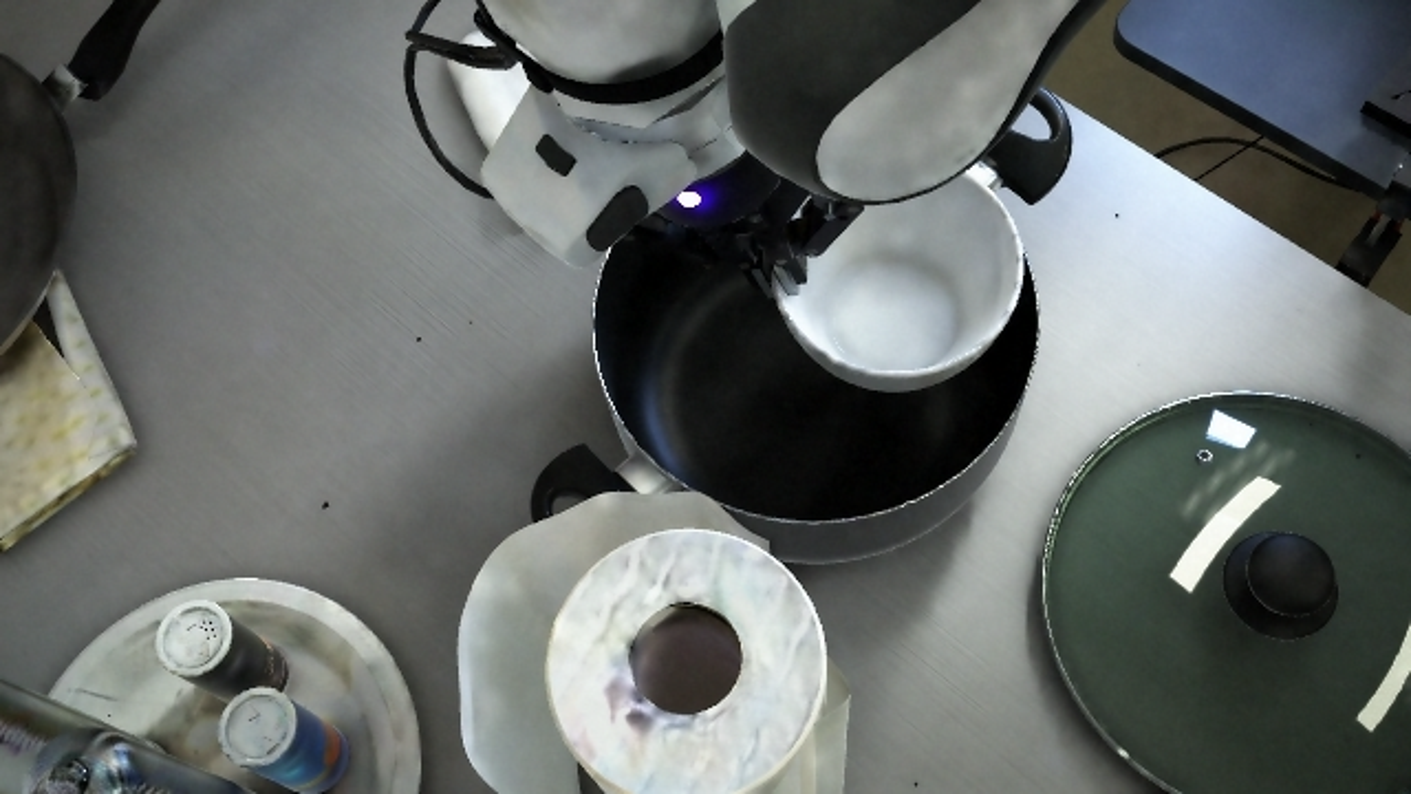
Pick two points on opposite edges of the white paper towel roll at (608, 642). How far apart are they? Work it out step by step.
Real size ~ 14.2 cm
Opposite edges: (458, 642), (824, 642)
Size in the image = 824 - 458 = 366 px
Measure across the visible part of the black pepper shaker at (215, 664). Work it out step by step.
Real size ~ 3.9 cm
Opposite edges: (200, 688), (243, 624)
Size in the image = sqrt((243 - 200)**2 + (688 - 624)**2) = 77 px
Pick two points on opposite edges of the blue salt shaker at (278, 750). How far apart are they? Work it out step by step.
Real size ~ 4.2 cm
Opposite edges: (265, 778), (301, 705)
Size in the image = sqrt((301 - 265)**2 + (778 - 705)**2) = 81 px
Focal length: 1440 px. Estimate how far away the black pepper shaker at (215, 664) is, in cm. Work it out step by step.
Depth = focal length * real size / size in the image = 1440 * 3.9 / 77 = 72.9 cm
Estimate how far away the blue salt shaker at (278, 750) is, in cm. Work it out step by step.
Depth = focal length * real size / size in the image = 1440 * 4.2 / 81 = 74.7 cm
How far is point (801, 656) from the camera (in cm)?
53.0
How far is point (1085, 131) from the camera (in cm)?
94.0
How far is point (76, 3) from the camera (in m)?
1.05
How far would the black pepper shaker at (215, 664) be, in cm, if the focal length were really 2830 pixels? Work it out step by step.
Depth = focal length * real size / size in the image = 2830 * 3.9 / 77 = 143.3 cm
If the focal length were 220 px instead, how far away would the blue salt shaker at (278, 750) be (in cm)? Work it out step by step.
Depth = focal length * real size / size in the image = 220 * 4.2 / 81 = 11.4 cm
